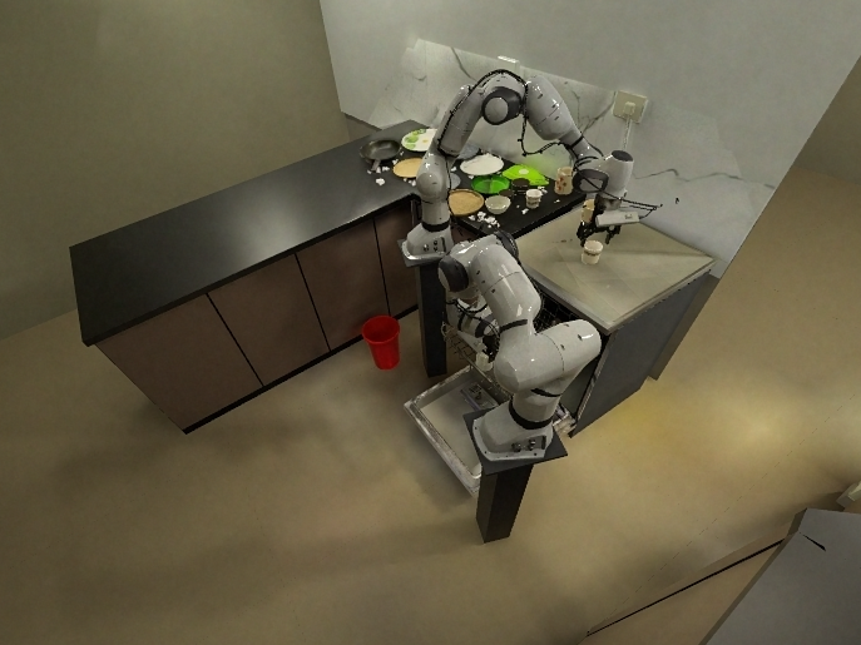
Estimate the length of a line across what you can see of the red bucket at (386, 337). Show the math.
Actual size ≈ 32.3 cm
Opposite edges: (380, 315), (380, 369)
Size in pixels = 369 − 315 = 54 px
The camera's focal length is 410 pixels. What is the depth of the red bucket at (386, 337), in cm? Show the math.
Distance from the camera = focal length × actual size / size in pixels = 410 × 32.3 / 54 = 245.2 cm
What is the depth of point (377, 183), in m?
2.223
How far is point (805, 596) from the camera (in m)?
0.517
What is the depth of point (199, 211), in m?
2.249
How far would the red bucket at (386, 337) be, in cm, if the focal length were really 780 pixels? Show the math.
Distance from the camera = focal length × actual size / size in pixels = 780 × 32.3 / 54 = 466.6 cm
